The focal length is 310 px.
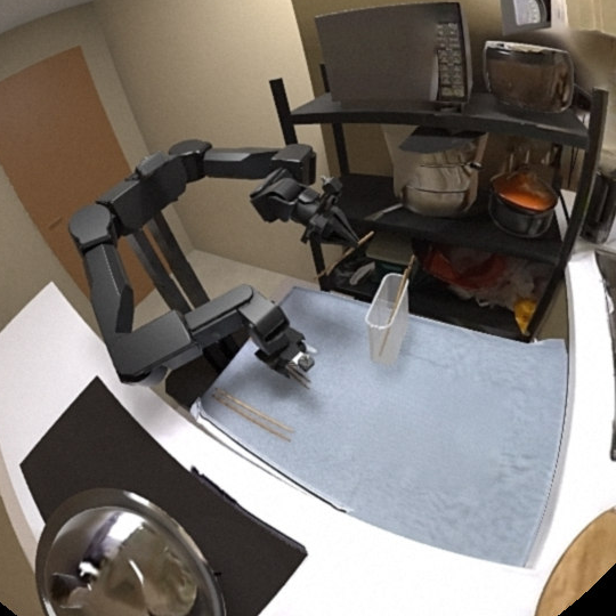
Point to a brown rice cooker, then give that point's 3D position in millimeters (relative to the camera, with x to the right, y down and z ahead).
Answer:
(524, 79), at (524, -496, 446)

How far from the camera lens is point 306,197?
0.565m

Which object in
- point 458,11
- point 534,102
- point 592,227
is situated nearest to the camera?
point 458,11

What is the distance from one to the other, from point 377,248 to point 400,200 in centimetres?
28.6

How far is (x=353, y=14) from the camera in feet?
1.684

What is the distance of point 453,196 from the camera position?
864mm

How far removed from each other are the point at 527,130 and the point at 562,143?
0.105 metres

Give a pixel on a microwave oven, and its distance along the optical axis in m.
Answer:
[366,59], 0.606 m

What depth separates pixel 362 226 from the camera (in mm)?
1069

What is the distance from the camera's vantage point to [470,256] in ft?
3.456

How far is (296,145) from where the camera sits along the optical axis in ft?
2.571

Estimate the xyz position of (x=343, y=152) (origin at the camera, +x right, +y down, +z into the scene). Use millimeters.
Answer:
(168, -681, 1230)

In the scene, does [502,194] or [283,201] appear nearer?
[283,201]

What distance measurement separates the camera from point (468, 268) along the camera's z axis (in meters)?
1.054

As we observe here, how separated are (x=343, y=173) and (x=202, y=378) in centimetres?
121.8

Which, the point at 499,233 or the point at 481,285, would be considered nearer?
the point at 499,233

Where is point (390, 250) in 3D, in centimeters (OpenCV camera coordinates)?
(34.3, -23.0, 122.3)

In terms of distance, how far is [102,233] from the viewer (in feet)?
1.945

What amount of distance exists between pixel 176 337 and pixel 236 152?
570 millimetres

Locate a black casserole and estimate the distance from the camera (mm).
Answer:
(524,194), 719 mm

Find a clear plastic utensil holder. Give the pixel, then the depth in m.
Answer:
[378, 316], 0.713 m

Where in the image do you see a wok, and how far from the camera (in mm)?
[142,570], 262 mm
